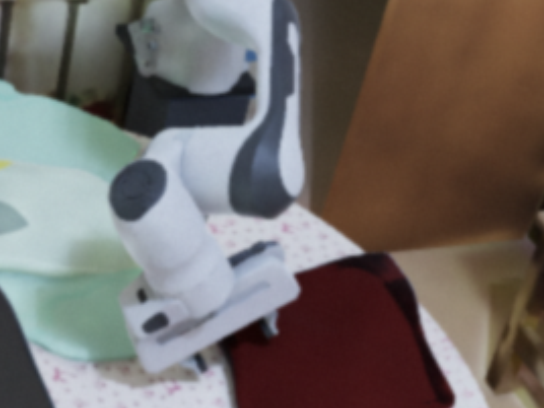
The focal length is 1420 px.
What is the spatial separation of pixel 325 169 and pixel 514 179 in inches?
18.89

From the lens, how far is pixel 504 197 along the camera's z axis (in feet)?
11.091

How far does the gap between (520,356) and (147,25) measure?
1123mm

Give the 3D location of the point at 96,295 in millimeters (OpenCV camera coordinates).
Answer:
(-219, 114, 1756)

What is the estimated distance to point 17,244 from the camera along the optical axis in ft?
5.747

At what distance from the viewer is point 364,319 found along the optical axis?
1727mm

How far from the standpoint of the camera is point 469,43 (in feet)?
9.935

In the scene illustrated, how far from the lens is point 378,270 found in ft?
5.901

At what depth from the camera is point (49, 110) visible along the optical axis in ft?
6.815

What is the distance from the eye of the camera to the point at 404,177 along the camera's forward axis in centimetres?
319.6

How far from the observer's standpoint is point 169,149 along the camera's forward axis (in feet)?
4.975

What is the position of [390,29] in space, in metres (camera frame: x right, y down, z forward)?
(0.239, -0.353, 2.911)

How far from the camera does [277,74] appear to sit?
60.41 inches

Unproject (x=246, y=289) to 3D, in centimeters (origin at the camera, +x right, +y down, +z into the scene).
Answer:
(-2.9, 9.6, 159.1)
